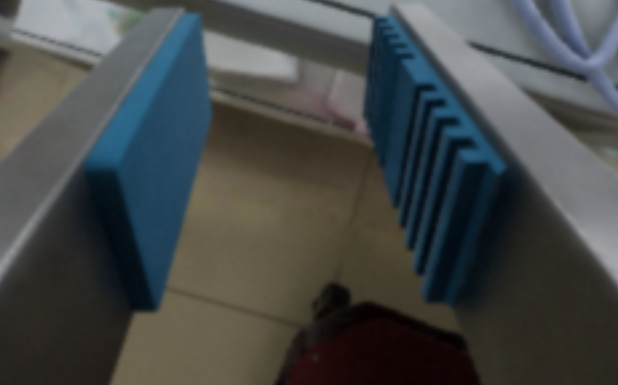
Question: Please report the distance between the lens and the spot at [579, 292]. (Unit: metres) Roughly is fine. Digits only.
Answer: 0.03

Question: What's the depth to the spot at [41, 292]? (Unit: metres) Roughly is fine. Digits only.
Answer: 0.03

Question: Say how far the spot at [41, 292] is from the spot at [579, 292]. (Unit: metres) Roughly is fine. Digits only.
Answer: 0.04

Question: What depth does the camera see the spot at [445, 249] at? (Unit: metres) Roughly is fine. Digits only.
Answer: 0.05

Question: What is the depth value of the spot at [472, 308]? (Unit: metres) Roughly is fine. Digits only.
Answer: 0.05

